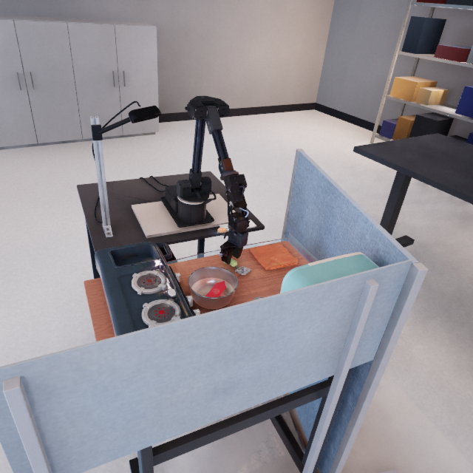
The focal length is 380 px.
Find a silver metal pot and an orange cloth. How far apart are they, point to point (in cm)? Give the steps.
Silver metal pot: at (204, 281), depth ≈ 96.5 cm
Orange cloth: at (265, 258), depth ≈ 107.9 cm
Gap across the image ≈ 17.1 cm
Depth gap = 107.9 − 96.5 = 11.4 cm
Total distance = √(gap across the image² + depth gap²) = √(17.1² + 11.4²) = 20.6 cm
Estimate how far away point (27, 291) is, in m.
1.936
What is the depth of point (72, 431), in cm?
60.4
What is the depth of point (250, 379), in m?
0.747
